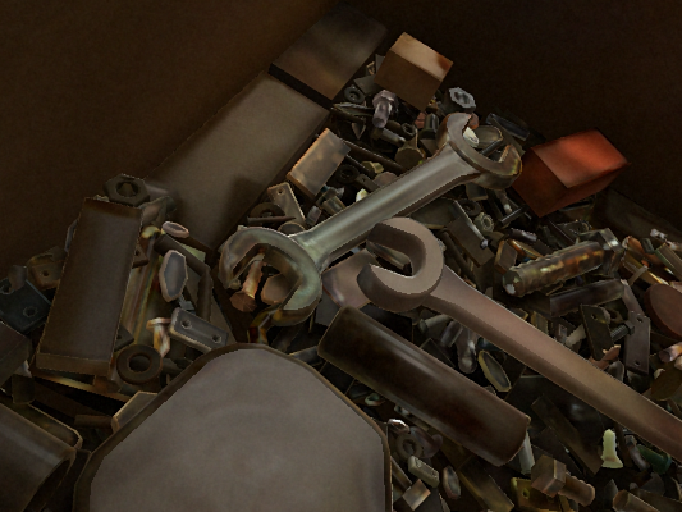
Estimate how far from the lens the long spanner at [443, 282] is. I need it in cm. 15.4 centimetres.
Let me know the depth of the dark brown block at [106, 255]. I need it in cm. 12.0 centimetres.
I want the one farther from the camera, the point at [261, 55] or the double ended wrench at [315, 250]. The point at [261, 55].
The point at [472, 250] or the orange block at [577, 168]: which one is nearer the camera? The point at [472, 250].
What depth would a depth sensor at the camera report for the thick bolt at [582, 259] in cm? 18.3 centimetres.
What is the distance between the camera and the point at [137, 199] in cm? 13.8 centimetres.
